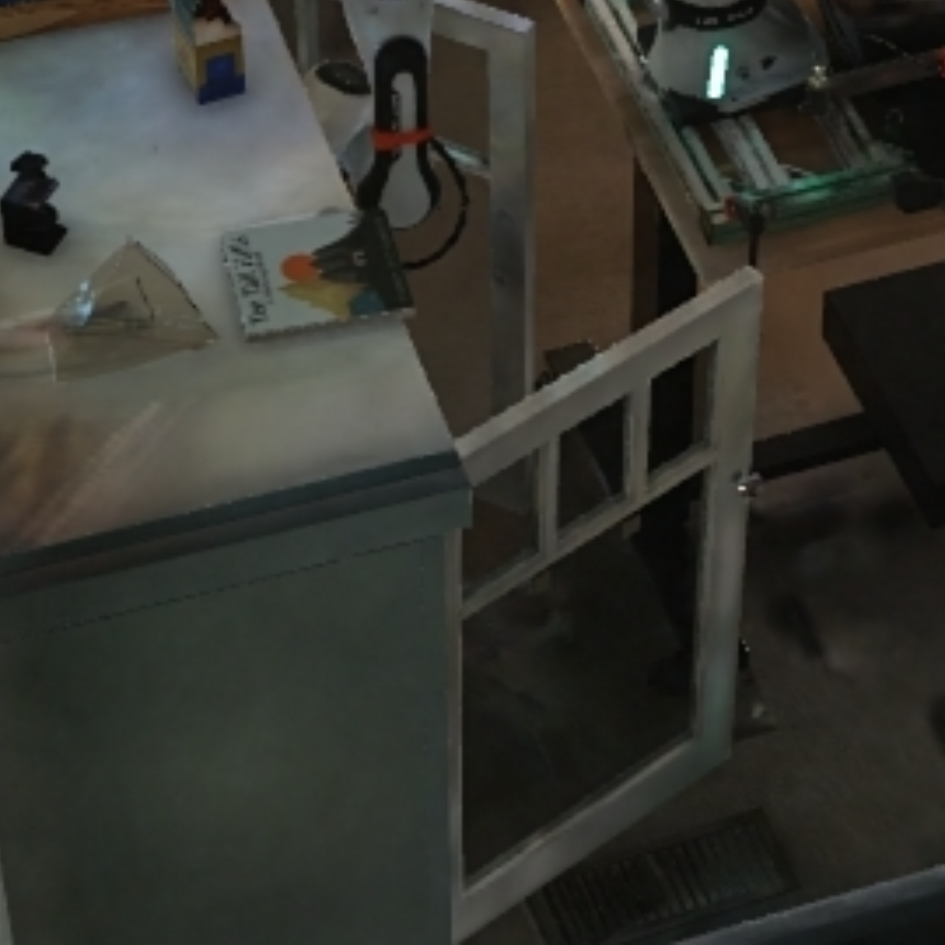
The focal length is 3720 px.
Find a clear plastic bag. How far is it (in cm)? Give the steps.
Pixel: (152, 327)
Opposite edges: (45, 327), (181, 286)
Size in the image = sqrt((181 - 45)**2 + (327 - 286)**2) = 142 px
Physical size ~ 14.7 cm
Depth = focal length * physical size / size in the image = 3720 * 14.7 / 142 = 385.1 cm
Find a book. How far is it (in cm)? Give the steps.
Pixel: (365, 285)
Opposite edges: (234, 288), (402, 259)
Size in the image = sqrt((402 - 234)**2 + (288 - 259)**2) = 170 px
Physical size ~ 18.1 cm
Depth = focal length * physical size / size in the image = 3720 * 18.1 / 170 = 396.1 cm
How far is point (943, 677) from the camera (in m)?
5.08
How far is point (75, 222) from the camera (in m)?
4.06
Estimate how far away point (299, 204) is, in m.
4.10
